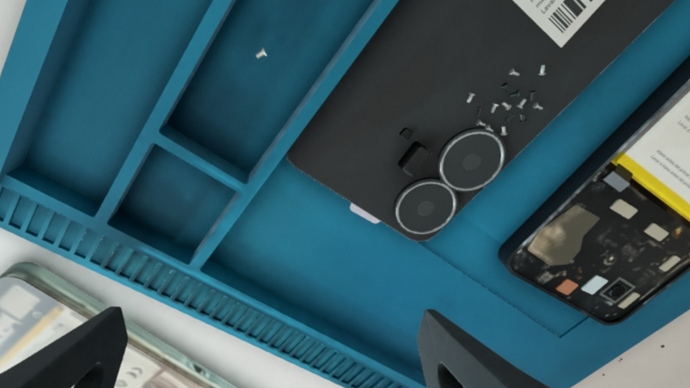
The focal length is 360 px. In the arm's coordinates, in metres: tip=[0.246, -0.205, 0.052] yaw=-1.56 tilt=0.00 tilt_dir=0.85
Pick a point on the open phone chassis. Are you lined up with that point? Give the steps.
Open phone chassis: pixel (642, 238)
Spot straight below the gripper: (279, 238)
Offset right in the image ≈ 0.150 m
Offset up in the image ≈ 0.006 m
Image right, in the arm's axes = (cos(yaw), sin(yaw)) = (cos(-1.56), sin(-1.56)) = (0.011, -1.000)
Image up, in the arm's axes = (-sin(yaw), cos(yaw)) = (1.000, 0.011)
Move = offset right * image right + offset up * image up = 0.150 * (0.011, -1.000) + 0.006 * (1.000, 0.011) = (0.008, -0.150) m
Goal = tip + move = (0.246, -0.205) + (0.008, -0.150) = (0.254, -0.355) m
Length of the move = sqrt(0.008^2 + (-0.150)^2) = 0.150 m
Lined up (within 0.02 m)? 0.150 >= 0.02, so no
